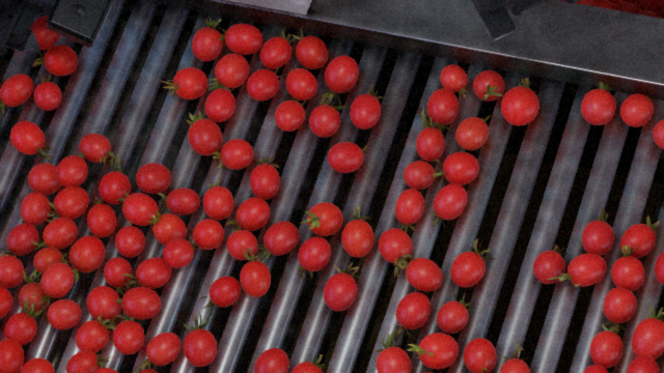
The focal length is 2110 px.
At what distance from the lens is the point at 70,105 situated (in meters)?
1.849

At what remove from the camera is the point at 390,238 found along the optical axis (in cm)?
169.6

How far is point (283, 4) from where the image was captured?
180.0cm

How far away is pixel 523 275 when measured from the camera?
1.680 m

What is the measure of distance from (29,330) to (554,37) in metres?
0.495

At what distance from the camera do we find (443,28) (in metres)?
1.762

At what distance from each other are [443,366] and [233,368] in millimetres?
177

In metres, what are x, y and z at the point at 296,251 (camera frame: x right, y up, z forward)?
(-0.029, -0.053, 1.734)

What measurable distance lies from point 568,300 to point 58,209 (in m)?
0.439

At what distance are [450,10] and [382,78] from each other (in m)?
0.127

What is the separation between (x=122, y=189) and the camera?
178.0 cm

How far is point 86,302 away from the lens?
1.756 meters

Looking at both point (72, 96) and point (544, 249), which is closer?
point (544, 249)

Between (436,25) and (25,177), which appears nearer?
(436,25)

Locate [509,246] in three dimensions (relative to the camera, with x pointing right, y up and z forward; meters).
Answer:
(0.143, -0.048, 1.698)

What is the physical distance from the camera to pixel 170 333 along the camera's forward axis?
1711 millimetres
